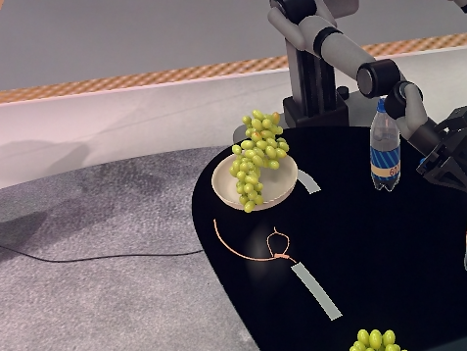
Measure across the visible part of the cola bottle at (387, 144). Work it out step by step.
True size ~ 6.2 cm
Edges: (370, 145), (399, 144)
Size in the image = sqrt((399 - 370)**2 + (145 - 144)**2) = 29 px
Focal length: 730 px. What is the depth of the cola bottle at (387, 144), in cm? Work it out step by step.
Depth = focal length * true size / size in the image = 730 * 6.2 / 29 = 156.1 cm
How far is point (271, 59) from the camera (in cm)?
277.3
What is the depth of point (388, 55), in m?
2.722
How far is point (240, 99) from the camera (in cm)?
261.0
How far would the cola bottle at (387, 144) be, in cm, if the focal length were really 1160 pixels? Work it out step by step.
Depth = focal length * true size / size in the image = 1160 * 6.2 / 29 = 248.0 cm
